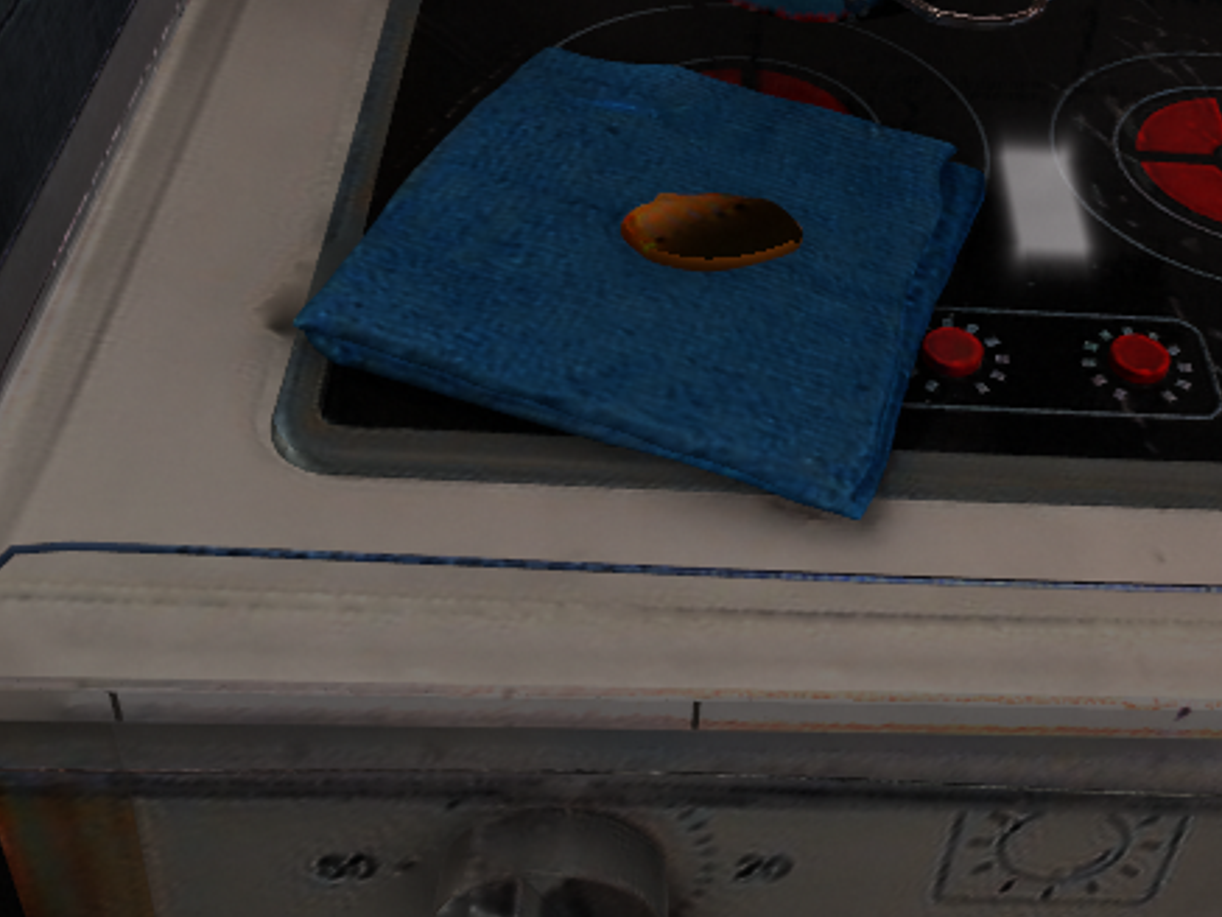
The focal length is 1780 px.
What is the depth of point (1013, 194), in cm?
38.8
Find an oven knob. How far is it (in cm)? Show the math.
Position in the image: (510, 912)
Opposite edges: (436, 893), (668, 893)
Size in the image = 668 - 436 = 232 px
Actual size ≈ 4.0 cm
Depth = focal length × actual size / size in the image = 1780 × 4.0 / 232 = 30.7 cm
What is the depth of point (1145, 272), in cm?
37.2
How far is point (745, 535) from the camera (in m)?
0.31
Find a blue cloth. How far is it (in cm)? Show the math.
Position in the image: (515, 188)
Opposite edges: (404, 181), (922, 337)
Size in the image = √((922 - 404)² + (337 - 181)²) = 541 px
Actual size ≈ 10.9 cm
Depth = focal length × actual size / size in the image = 1780 × 10.9 / 541 = 35.9 cm
